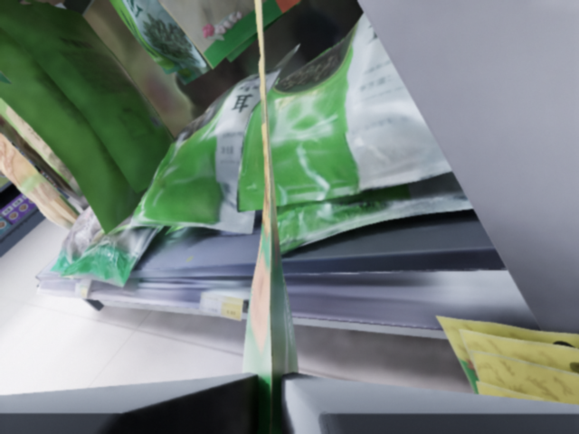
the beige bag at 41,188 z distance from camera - 93.3 cm
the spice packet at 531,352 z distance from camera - 20.8 cm
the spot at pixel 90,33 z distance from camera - 72.5 cm
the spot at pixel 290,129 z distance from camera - 37.3 cm
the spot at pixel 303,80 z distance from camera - 39.7 cm
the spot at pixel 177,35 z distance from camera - 45.7 cm
